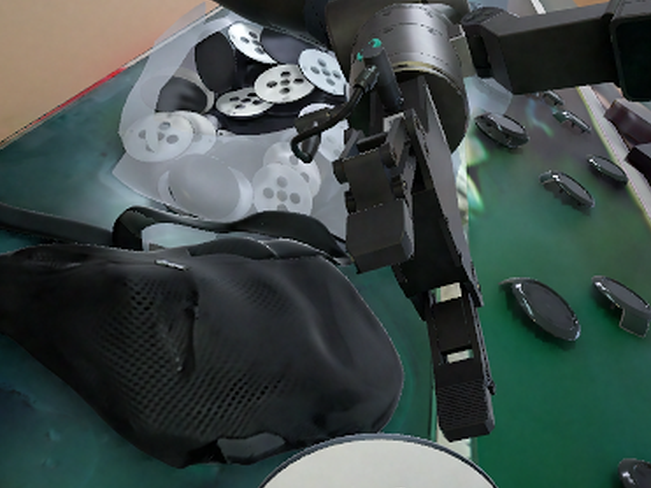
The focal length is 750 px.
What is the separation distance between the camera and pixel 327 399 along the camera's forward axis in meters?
0.477

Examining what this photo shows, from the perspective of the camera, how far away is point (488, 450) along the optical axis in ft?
1.868

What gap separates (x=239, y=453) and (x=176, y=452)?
38 mm

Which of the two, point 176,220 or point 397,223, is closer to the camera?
point 397,223

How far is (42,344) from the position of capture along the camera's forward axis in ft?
1.424

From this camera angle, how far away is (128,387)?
0.409 metres

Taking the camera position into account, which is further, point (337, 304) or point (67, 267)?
point (337, 304)

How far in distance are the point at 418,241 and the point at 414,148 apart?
35 millimetres

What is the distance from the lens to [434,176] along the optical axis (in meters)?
0.263

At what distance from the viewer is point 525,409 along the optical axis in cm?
64.0

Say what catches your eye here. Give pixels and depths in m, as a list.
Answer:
- black bag (265,351): 0.447 m

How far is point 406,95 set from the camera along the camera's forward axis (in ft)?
1.052

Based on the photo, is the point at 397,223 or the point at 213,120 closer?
the point at 397,223

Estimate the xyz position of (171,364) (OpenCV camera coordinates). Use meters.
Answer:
(-0.085, 0.066, 0.412)

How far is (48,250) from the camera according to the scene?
0.455 metres

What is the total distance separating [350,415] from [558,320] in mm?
365

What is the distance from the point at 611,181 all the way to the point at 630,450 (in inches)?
34.04

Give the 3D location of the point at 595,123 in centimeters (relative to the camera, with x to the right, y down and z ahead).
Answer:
(65.8, -29.2, 181.8)
